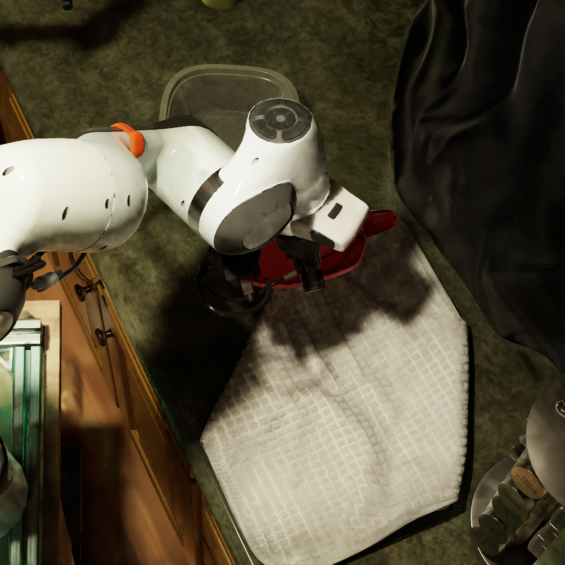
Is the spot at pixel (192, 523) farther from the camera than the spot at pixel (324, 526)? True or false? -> true
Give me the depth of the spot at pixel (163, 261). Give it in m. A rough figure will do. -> It's about 2.0 m away.
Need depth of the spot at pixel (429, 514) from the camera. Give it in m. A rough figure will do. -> 1.9 m from the camera.
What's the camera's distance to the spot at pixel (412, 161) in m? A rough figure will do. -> 2.1 m from the camera.
